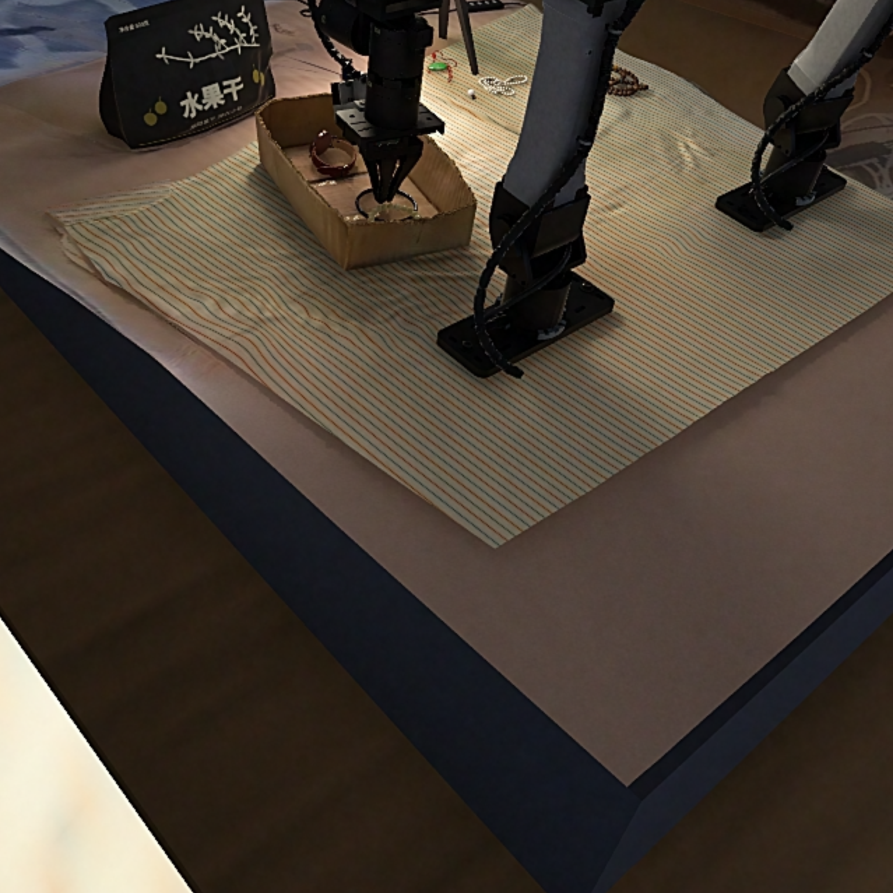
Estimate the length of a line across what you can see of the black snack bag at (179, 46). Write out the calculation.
Physical size ≈ 15.0 cm
Edges: (167, 1), (202, 132)
Size in pixels = √((202 − 167)² + (132 − 1)²) = 136 px
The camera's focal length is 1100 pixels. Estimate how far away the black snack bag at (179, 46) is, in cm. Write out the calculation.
Depth = focal length × physical size / size in pixels = 1100 × 15.0 / 136 = 121.3 cm
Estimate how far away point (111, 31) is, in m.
1.194
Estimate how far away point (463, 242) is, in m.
1.192
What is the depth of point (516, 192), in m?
1.004
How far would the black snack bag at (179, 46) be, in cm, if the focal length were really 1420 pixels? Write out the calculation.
Depth = focal length × physical size / size in pixels = 1420 × 15.0 / 136 = 156.6 cm
